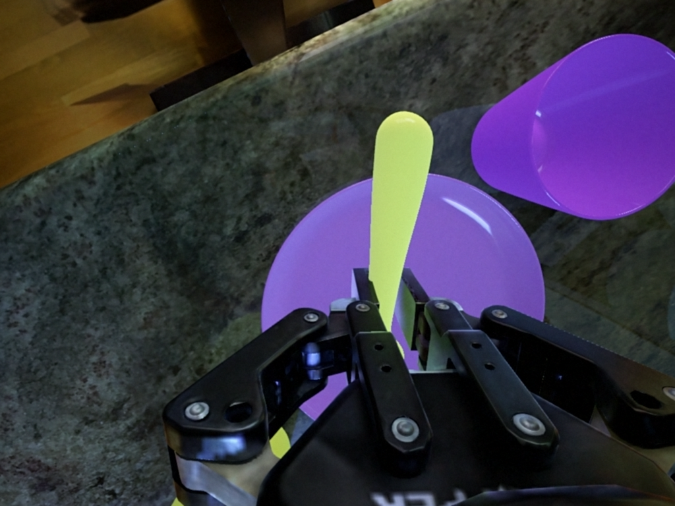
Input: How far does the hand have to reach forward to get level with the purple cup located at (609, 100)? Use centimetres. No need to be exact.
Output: Approximately 4 centimetres.
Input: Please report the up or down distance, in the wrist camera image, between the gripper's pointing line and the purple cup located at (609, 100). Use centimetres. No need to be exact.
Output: Estimate: 8 centimetres up.
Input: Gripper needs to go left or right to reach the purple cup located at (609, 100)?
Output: Going by the photo, right.
